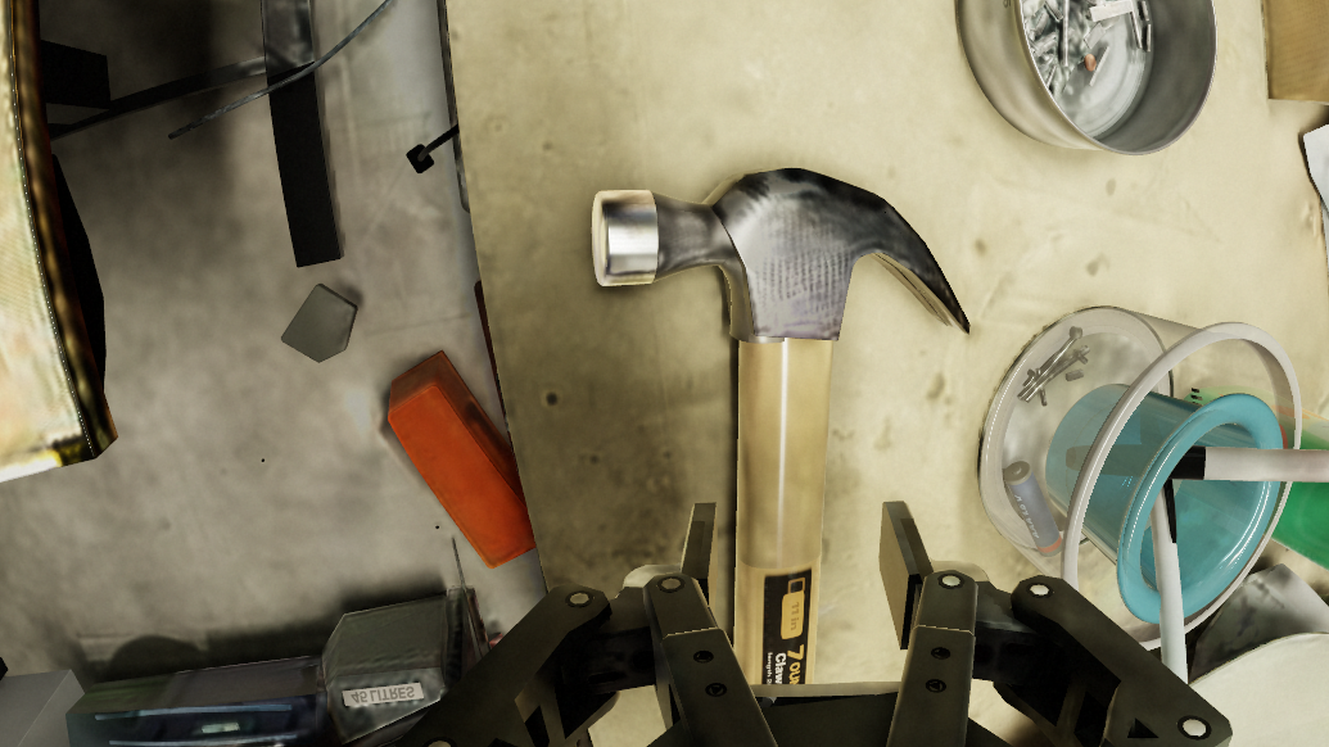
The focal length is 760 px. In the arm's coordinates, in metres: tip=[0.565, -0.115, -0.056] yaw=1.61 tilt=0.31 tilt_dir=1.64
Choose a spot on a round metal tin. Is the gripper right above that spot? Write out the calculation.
Round metal tin: at (994, 42)
Spot straight below the gripper: (780, 505)
Offset right in the picture ≈ 0.065 m
Offset up in the picture ≈ 0.132 m
Picture right, in the arm's axes = (cos(yaw), sin(yaw)) = (cos(1.61), sin(1.61)) = (-0.039, 0.999)
Picture up, in the arm's axes = (-sin(yaw), cos(yaw)) = (-0.999, -0.039)
Move = offset right * picture right + offset up * picture up = 0.065 * (-0.039, 0.999) + 0.132 * (-0.999, -0.039) = (-0.134, 0.060) m
New position = tip + move = (0.565, -0.115) + (-0.134, 0.060) = (0.431, -0.055) m
Length of the move = sqrt((-0.134)^2 + 0.060^2) = 0.147 m
Lined up (within 0.02 m)? 0.147 >= 0.02, so no
